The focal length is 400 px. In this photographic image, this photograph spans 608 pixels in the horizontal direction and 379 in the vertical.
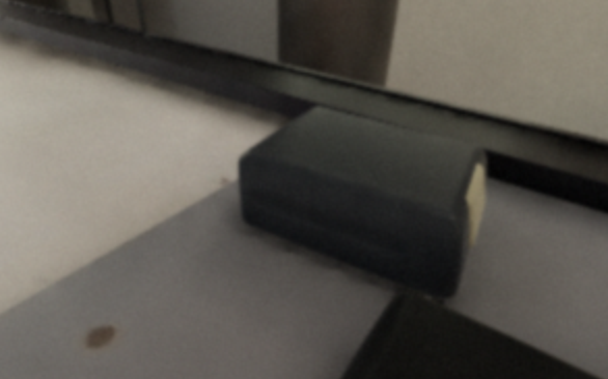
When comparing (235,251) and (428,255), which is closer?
(428,255)

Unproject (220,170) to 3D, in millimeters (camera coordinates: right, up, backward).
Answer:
(-41, 9, -200)

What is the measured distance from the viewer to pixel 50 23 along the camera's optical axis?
1.236 feet

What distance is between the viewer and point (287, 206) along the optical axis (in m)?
0.132

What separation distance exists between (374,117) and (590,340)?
0.141 metres

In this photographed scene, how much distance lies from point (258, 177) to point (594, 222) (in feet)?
0.460

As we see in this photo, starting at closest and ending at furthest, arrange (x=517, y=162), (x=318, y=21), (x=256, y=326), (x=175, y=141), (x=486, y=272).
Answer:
(x=256, y=326)
(x=486, y=272)
(x=517, y=162)
(x=175, y=141)
(x=318, y=21)

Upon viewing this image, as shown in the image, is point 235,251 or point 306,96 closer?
point 235,251

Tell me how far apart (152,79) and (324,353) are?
0.281 m

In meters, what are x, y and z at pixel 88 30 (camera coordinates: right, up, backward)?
(-0.187, 0.137, -0.363)

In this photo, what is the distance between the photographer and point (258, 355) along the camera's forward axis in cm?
10.1

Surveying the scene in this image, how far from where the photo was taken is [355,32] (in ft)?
1.577

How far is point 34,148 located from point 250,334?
174 millimetres

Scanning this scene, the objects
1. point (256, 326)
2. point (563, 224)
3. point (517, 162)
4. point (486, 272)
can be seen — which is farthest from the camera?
point (517, 162)

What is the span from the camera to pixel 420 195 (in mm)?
116

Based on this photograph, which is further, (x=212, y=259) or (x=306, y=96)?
(x=306, y=96)

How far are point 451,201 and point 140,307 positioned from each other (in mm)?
95

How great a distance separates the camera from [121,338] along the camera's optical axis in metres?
0.104

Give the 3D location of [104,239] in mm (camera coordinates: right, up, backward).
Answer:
(-75, -19, -151)

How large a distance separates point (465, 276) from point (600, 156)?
0.112 m

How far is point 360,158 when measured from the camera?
135mm

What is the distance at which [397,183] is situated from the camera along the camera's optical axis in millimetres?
122

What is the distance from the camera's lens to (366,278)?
0.417ft
